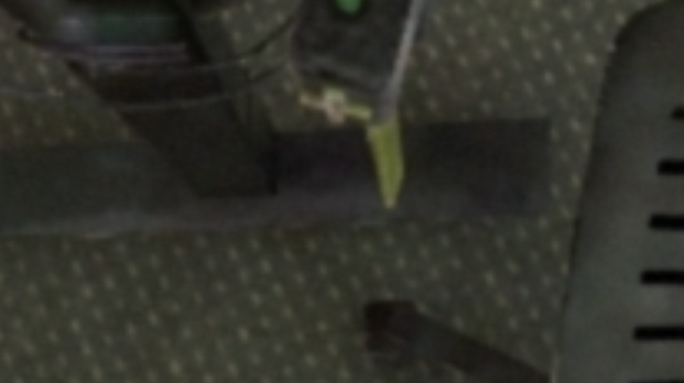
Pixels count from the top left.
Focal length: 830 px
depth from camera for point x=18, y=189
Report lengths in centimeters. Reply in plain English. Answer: From the viewpoint of this photo, point x=18, y=189 is 79.7 cm away.
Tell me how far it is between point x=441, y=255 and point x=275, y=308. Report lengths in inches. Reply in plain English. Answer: Straight-line distance, point x=441, y=255 to point x=275, y=308: 7.0 in.
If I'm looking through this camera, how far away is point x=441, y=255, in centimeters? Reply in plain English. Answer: Along the camera's viewing axis, point x=441, y=255 is 84.6 cm out.
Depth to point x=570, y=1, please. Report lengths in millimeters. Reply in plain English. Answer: Measured from the camera, point x=570, y=1 is 896 mm away.
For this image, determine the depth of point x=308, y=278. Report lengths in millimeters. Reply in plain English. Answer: From the lens, point x=308, y=278 is about 847 mm away.
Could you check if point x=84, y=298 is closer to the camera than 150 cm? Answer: Yes
